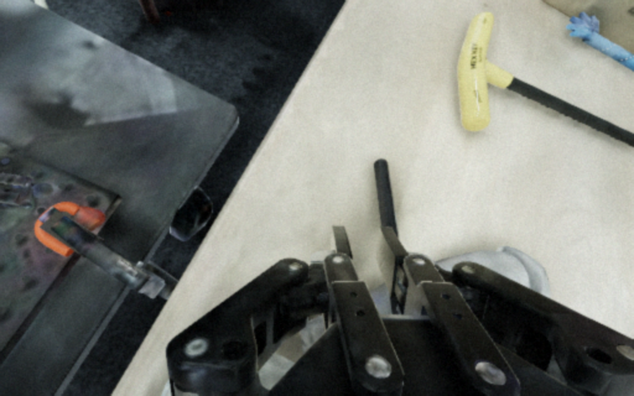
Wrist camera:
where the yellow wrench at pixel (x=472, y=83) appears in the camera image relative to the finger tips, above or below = above
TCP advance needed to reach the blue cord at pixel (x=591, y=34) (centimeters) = 20.9
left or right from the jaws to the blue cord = right
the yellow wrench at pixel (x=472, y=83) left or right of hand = right
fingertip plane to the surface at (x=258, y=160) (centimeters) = 4.3
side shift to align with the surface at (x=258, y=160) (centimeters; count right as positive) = -6.4
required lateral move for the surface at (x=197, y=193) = left
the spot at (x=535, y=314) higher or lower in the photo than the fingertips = lower
